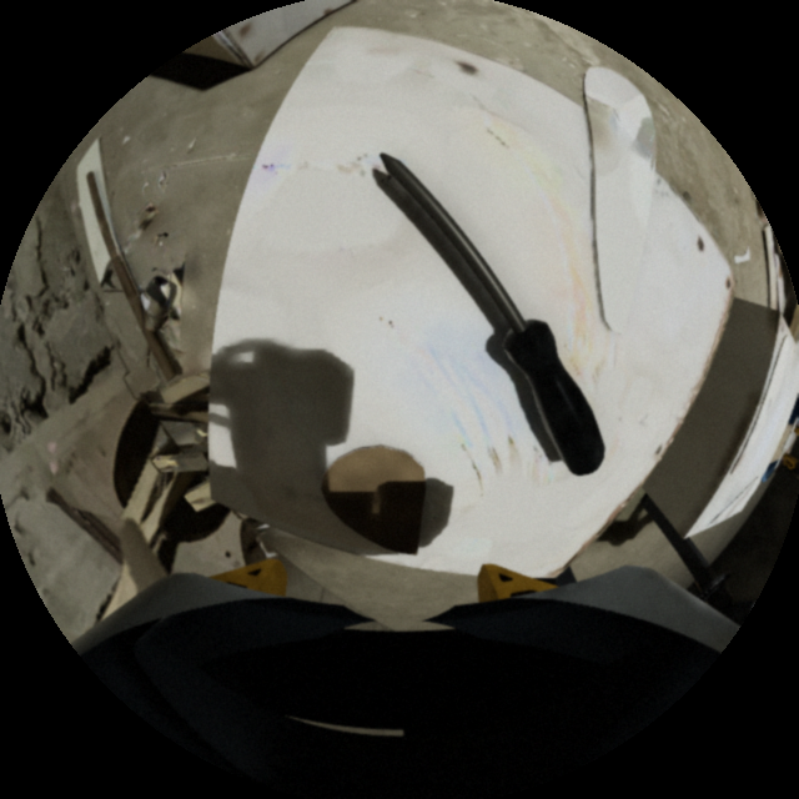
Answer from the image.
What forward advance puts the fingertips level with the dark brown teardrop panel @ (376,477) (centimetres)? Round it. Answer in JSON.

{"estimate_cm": 5}

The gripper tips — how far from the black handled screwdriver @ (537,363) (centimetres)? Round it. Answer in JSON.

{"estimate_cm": 10}

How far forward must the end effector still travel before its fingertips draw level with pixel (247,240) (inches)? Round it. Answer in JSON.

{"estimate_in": 2}

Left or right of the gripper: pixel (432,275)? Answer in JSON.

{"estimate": "right"}

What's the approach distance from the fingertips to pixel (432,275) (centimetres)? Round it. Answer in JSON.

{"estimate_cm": 6}

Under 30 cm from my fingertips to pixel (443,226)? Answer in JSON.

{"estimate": true}

